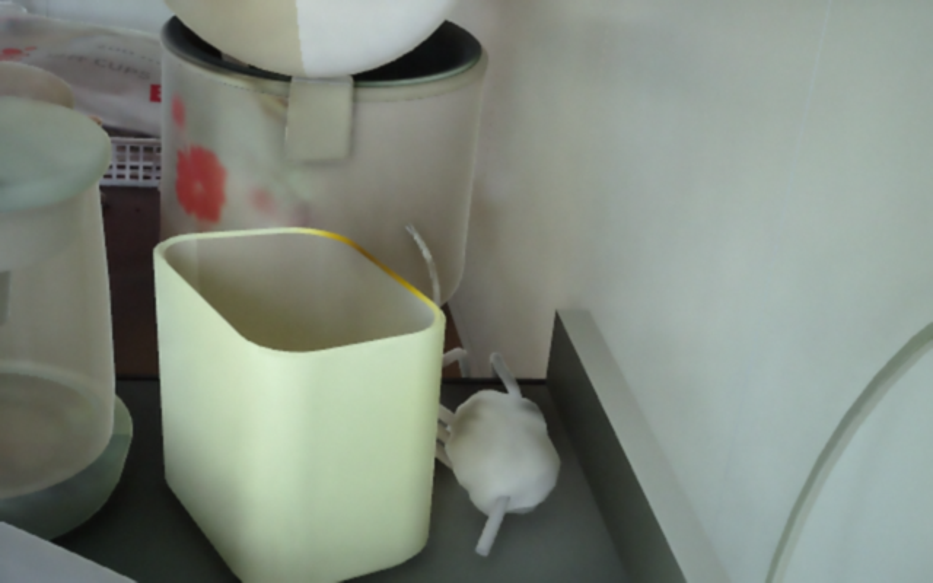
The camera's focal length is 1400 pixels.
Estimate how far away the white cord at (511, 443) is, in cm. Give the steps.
Physical span ≈ 5.8 cm
Opposite edges: (453, 469), (546, 429)
Apparent span = √((546 − 453)² + (469 − 429)²) = 101 px
Depth = focal length × physical span ÷ apparent span = 1400 × 5.8 ÷ 101 = 80.4 cm
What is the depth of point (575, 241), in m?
0.94
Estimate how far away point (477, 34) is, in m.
1.28
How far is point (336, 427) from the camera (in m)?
0.67
